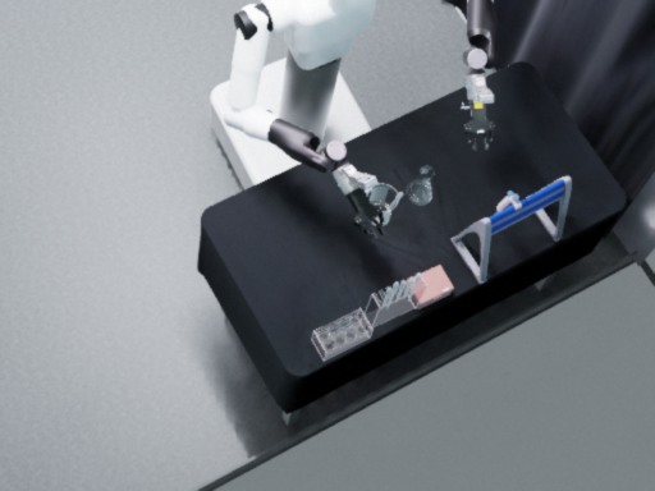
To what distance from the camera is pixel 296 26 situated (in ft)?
10.940

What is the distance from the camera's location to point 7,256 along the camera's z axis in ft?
13.998

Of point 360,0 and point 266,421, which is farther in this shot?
point 266,421

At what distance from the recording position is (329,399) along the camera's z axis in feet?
13.652

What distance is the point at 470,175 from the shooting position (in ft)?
12.204

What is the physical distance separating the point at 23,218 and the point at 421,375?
5.029 ft

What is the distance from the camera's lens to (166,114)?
4.552 meters

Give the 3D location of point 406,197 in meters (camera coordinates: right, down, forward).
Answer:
(0.240, -0.146, 3.670)

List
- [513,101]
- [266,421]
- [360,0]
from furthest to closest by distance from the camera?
[266,421]
[513,101]
[360,0]

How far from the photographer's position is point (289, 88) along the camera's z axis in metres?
3.843

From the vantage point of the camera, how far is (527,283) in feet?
12.811

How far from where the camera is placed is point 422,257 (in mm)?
3595

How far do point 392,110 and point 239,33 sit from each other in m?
1.411

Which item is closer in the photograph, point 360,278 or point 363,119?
point 360,278

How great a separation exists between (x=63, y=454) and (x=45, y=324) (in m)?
0.469

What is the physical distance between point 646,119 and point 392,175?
0.879 m

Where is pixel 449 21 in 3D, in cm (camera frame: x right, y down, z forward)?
(49.1, -90.3, 483.6)
